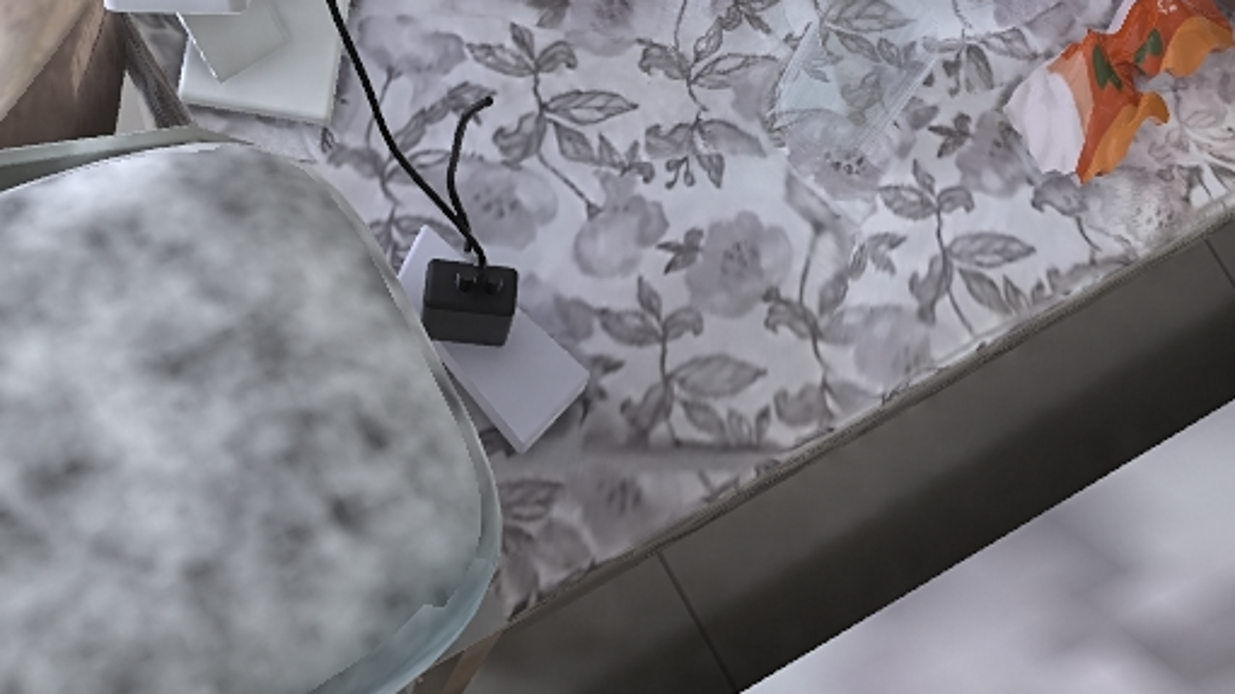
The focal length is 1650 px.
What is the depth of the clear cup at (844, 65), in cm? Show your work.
Physical size ≈ 9.7 cm
Edges: (788, 65), (934, 65)
Size in the image = 934 - 788 = 146 px
Depth = focal length × physical size / size in the image = 1650 × 9.7 / 146 = 109.6 cm
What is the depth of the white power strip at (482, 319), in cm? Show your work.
Physical size ≈ 14.0 cm
Edges: (416, 237), (558, 415)
Size in the image = √((558 - 416)² + (415 - 237)²) = 228 px
Depth = focal length × physical size / size in the image = 1650 × 14.0 / 228 = 101.3 cm
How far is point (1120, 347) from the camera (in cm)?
198.2
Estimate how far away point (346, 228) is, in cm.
59.2
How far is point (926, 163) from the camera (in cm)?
114.2
